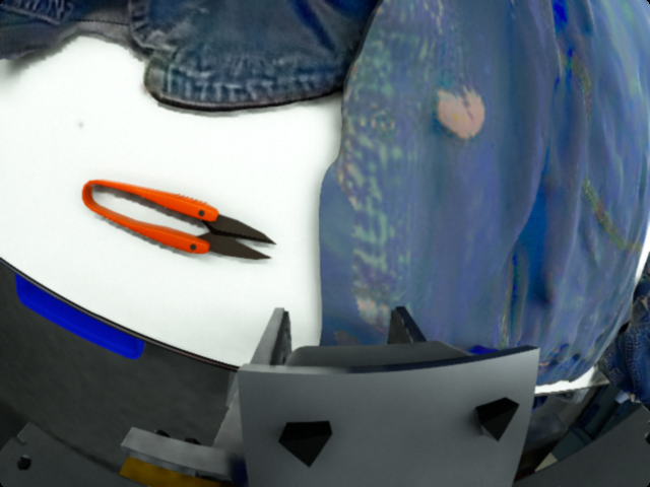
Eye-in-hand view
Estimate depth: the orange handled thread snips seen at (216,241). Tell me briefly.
That's 12.4cm.
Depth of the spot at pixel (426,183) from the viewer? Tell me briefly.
Maybe 12.6cm.
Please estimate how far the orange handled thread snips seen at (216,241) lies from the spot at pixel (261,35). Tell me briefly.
Just about 9.9cm.
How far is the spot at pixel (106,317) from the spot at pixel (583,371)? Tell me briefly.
I get 52.5cm.
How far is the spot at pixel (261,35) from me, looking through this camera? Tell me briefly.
Around 9.8cm.
